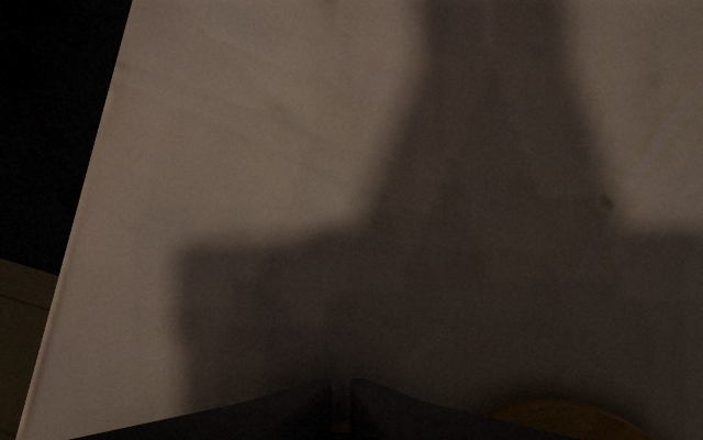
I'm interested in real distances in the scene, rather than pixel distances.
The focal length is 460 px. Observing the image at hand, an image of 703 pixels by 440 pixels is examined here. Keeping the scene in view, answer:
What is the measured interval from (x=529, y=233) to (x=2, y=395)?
1151mm

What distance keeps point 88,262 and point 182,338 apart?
2.2 centimetres

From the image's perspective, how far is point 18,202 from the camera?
63.5 centimetres

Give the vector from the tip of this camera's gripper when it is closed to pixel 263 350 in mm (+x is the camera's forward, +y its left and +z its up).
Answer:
(5, 15, 10)

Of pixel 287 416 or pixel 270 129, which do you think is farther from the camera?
pixel 270 129

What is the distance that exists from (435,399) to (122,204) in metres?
0.07

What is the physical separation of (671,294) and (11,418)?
1170 mm

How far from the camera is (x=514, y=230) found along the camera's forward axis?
3.28 inches

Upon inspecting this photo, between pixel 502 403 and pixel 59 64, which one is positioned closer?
pixel 502 403

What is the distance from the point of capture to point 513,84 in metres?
0.08

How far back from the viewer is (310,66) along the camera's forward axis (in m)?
0.08

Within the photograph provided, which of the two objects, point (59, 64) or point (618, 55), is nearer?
point (618, 55)

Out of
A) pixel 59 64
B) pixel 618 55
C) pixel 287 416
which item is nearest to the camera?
pixel 287 416

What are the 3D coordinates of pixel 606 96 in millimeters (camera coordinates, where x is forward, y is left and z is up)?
(82, -46, 22)

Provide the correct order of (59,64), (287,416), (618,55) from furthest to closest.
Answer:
(59,64) → (618,55) → (287,416)

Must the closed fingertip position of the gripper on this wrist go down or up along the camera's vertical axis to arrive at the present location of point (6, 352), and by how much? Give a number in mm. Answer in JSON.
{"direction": "down", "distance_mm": 227}

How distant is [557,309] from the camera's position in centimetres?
8.4

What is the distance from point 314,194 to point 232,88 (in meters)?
0.02

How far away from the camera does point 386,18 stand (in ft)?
0.27

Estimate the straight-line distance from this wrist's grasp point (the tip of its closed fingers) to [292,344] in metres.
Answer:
0.01

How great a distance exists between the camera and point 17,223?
0.64m

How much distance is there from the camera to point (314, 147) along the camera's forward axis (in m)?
0.08

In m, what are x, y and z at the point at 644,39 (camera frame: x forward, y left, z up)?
(0.082, -0.052, 0.032)

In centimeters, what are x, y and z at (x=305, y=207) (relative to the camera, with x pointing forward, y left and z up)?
(8.4, 0.8, 0.2)

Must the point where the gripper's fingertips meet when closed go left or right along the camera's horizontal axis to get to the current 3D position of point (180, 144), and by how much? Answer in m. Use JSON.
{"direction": "left", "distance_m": 0.029}

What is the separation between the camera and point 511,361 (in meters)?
0.08

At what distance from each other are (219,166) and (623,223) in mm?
74
